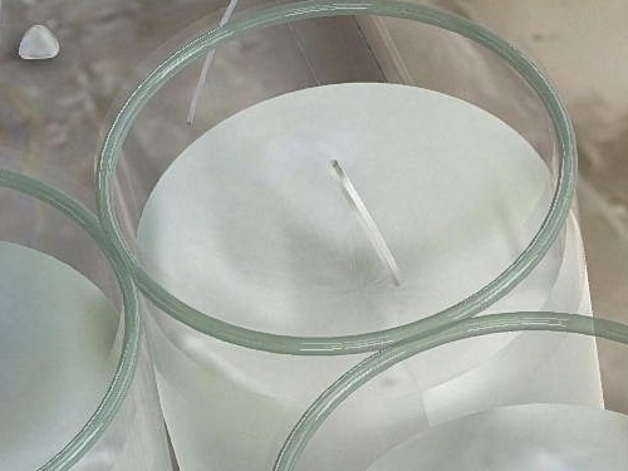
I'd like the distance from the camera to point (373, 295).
From the lens, point (373, 295) is about 56.2 cm away.
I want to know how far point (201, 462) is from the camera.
By my estimate, point (201, 462) is 55.8 cm from the camera.
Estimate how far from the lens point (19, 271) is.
Point (19, 271) is at a depth of 55.6 cm.
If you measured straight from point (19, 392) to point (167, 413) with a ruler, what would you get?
As the crow flies, point (19, 392) to point (167, 413) is 2.8 cm.
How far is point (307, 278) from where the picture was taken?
From where the picture was taken, point (307, 278) is about 56.4 cm away.
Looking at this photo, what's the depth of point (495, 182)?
Seen from the camera, point (495, 182) lies at a depth of 56.3 cm.
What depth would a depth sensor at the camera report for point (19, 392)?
The z-distance from the camera to point (19, 392) is 54.8 cm.
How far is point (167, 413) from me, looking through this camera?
The camera is separated from point (167, 413) by 56.1 cm.
